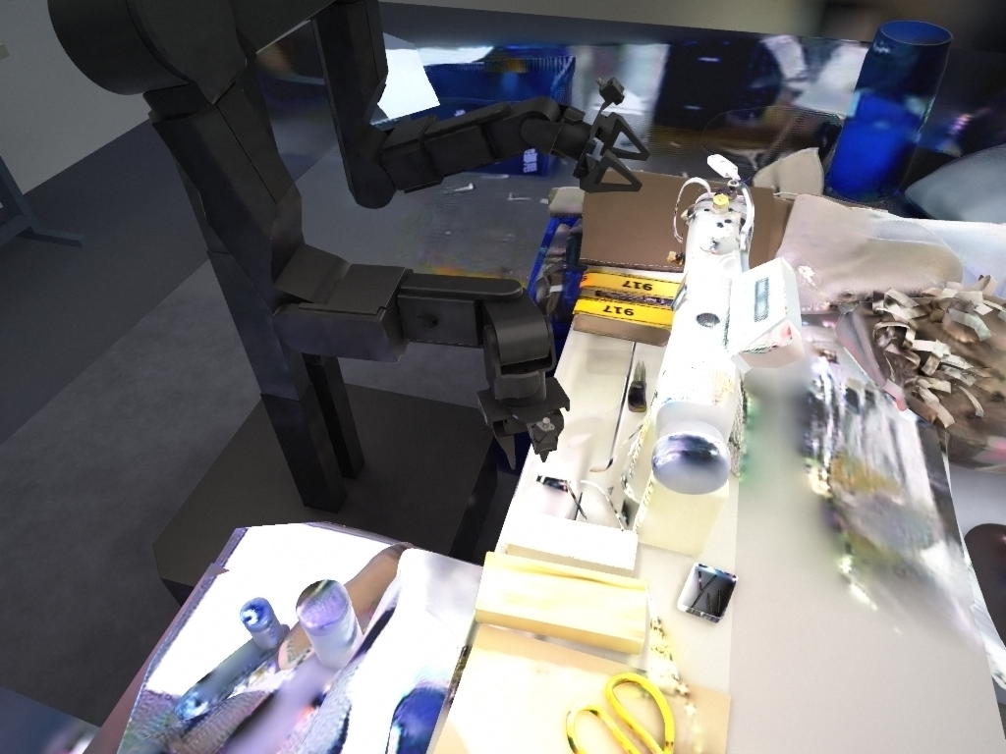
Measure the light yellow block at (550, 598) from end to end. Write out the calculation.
Actual span ≈ 18.4 cm
Edge pixels: (479, 584), (645, 618)
Span in pixels = √((645 − 479)² + (618 − 584)²) = 169 px
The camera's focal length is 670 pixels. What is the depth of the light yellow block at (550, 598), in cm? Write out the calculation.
Depth = focal length × actual span ÷ span in pixels = 670 × 18.4 ÷ 169 = 72.9 cm
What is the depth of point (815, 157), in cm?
180.8
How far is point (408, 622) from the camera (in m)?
0.867
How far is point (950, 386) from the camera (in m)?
0.979
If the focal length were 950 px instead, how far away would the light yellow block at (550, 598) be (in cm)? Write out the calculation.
Depth = focal length × actual span ÷ span in pixels = 950 × 18.4 ÷ 169 = 103.4 cm
